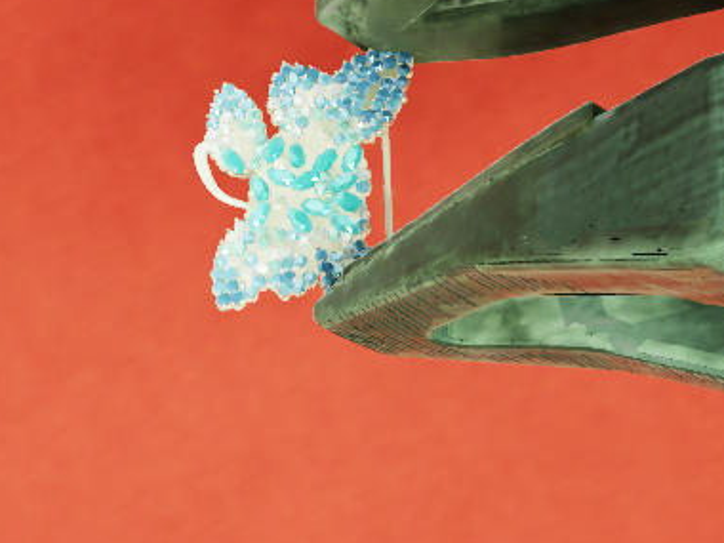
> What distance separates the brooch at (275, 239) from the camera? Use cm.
around 24 cm
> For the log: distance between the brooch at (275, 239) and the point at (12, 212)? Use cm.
around 15 cm
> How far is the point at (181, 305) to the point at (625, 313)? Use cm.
around 17 cm
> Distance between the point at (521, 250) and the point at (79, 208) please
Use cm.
around 20 cm
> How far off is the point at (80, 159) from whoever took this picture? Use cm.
around 38 cm
